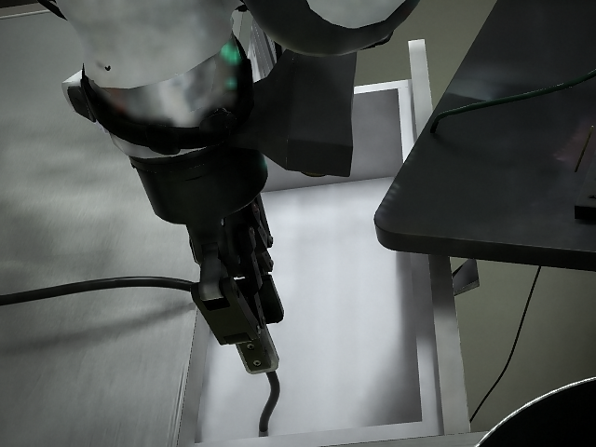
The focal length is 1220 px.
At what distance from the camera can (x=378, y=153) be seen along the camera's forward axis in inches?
54.59

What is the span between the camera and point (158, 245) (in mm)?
1051

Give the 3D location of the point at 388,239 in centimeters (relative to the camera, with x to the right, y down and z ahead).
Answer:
(7.3, 1.3, 98.4)

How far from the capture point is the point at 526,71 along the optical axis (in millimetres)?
1143

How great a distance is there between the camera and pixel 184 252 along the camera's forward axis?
1036mm

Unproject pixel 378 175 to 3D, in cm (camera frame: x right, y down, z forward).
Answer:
(9.3, -5.5, 140.4)

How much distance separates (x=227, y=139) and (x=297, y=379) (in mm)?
510

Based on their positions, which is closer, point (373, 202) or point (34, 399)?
point (34, 399)

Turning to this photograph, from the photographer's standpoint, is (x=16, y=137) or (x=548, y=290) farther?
(x=548, y=290)

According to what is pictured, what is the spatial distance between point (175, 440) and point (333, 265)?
462mm

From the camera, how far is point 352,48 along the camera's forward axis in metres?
0.607

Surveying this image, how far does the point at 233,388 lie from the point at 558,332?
118.9 cm

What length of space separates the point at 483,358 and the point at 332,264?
0.977 meters

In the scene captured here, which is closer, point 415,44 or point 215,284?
point 215,284

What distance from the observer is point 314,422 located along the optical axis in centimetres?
110.6

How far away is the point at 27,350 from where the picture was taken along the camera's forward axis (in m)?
0.965

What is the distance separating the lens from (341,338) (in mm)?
1192
